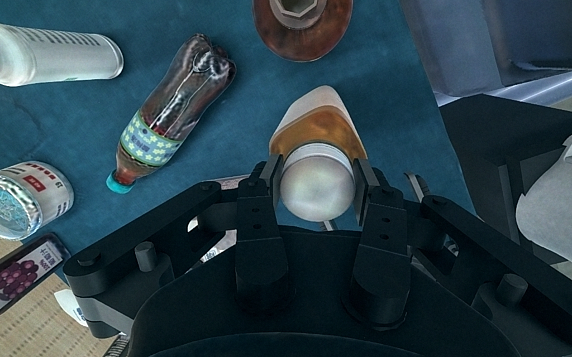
how far away is the white drink bottle at [79, 52] from the camera in this shot
=> Looks like 10.6 in.
how far away is the cola bottle at [194, 92] from the camera in this shot
=> Looks like 11.2 in.
how far away is the point at [171, 113] from the camera in this shot
=> Looks like 11.6 in.
how far away is the point at [148, 5] from the camera in this shot
=> Looks like 12.1 in.
